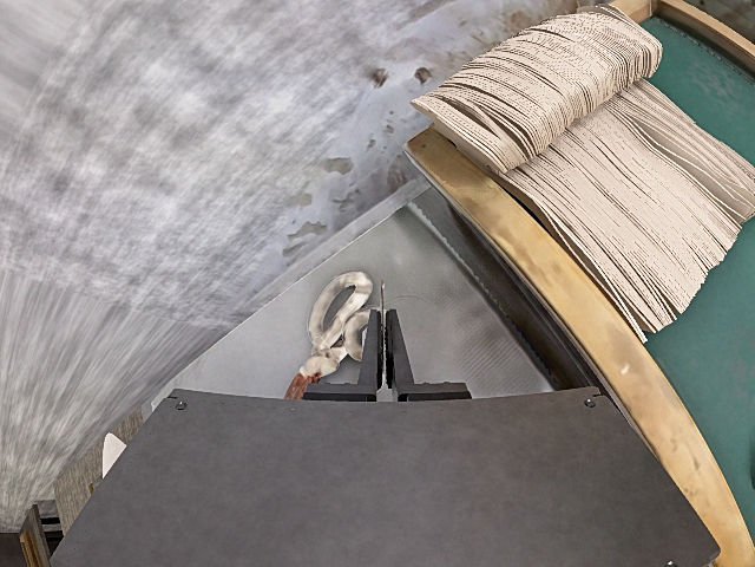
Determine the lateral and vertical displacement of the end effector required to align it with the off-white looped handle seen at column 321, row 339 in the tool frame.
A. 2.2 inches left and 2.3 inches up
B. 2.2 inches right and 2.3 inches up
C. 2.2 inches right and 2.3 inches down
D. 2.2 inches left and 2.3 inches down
D

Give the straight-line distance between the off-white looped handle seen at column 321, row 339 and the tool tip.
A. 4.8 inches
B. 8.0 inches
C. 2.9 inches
A

